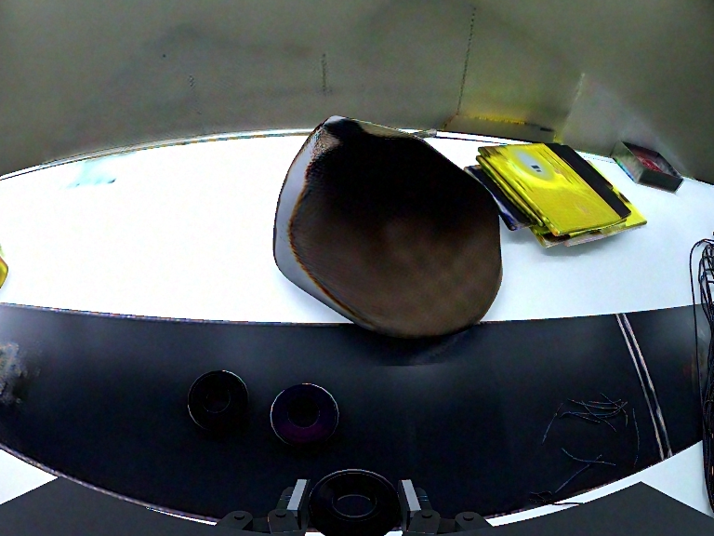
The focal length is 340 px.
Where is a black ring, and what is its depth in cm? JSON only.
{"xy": [329, 488], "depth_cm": 16.2}
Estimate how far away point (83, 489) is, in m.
0.03
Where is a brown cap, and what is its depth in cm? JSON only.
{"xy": [400, 274], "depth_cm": 28.6}
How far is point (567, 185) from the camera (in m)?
0.40
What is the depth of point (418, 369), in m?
0.28
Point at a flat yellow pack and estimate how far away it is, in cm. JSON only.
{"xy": [527, 167], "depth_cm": 41.5}
